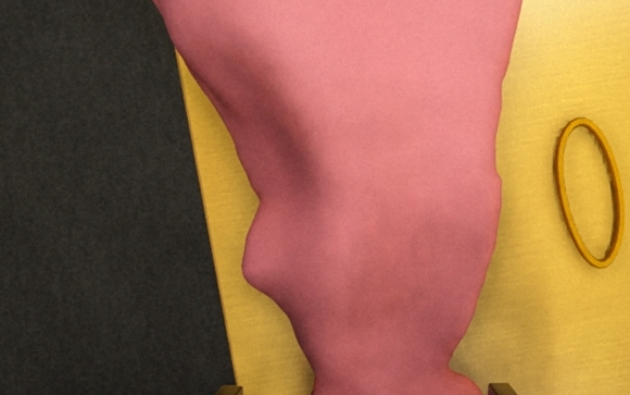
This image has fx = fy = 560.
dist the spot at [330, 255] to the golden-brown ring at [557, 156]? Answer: My estimate is 11.3 cm.
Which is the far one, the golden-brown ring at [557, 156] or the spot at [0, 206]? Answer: The spot at [0, 206], by depth.
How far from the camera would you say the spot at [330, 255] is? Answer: It's 18.5 cm away.
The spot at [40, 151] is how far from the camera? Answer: Its depth is about 104.6 cm.
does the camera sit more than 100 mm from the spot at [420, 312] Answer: Yes.
